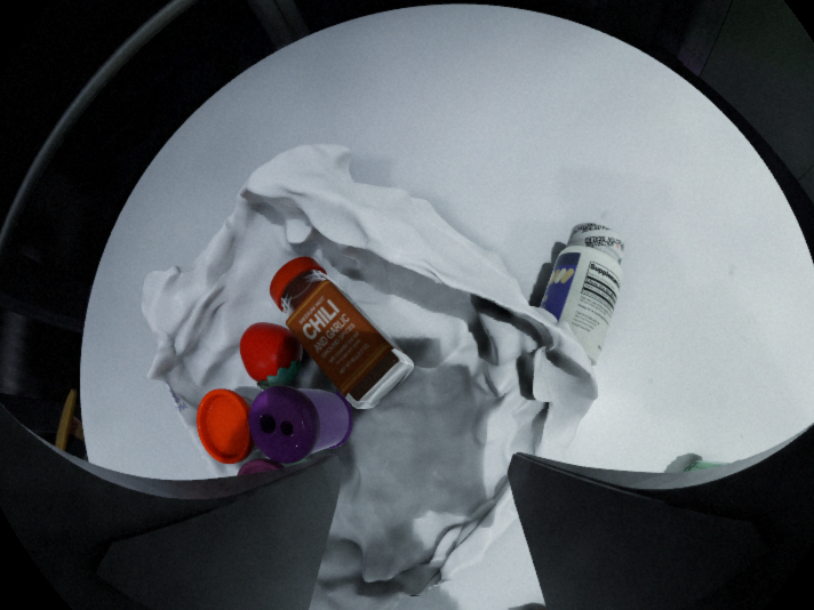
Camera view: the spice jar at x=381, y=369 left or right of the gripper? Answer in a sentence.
It's left for the spice jar at x=381, y=369.
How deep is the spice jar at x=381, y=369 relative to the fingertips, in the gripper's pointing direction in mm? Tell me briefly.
Estimated 79mm.
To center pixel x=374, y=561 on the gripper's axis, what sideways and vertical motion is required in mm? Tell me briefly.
Just 31mm left and 130mm down.
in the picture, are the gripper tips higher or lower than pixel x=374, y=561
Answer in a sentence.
In the picture, the gripper tips appear higher than pixel x=374, y=561.
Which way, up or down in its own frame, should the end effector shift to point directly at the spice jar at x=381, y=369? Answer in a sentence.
It's down in the gripper's frame.
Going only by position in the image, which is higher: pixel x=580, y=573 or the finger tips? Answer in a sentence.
The finger tips are higher in the image.
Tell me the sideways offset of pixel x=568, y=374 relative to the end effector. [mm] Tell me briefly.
77mm right, roughly.
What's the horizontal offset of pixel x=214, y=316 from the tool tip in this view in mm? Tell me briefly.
158mm left, roughly.
